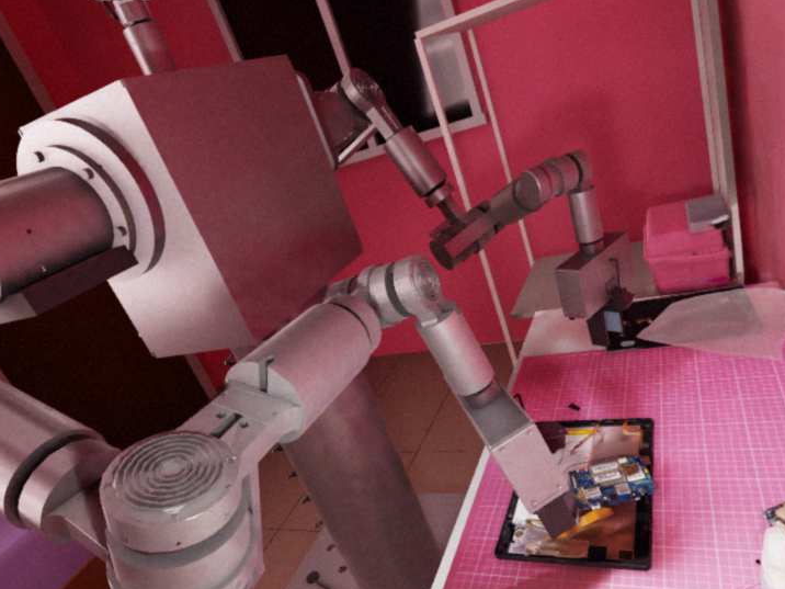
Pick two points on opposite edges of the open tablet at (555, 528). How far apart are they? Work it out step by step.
Physical size ~ 17.0 cm
Edges: (502, 527), (652, 532)
Size in pixels = sqrt((652 - 502)**2 + (532 - 527)**2) = 150 px
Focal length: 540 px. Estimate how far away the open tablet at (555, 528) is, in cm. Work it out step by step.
Depth = focal length * physical size / size in pixels = 540 * 17.0 / 150 = 61.2 cm
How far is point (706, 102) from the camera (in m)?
1.527
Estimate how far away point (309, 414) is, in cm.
34.3
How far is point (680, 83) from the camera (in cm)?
194.4
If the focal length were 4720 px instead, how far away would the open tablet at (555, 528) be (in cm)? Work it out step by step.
Depth = focal length * physical size / size in pixels = 4720 * 17.0 / 150 = 534.9 cm
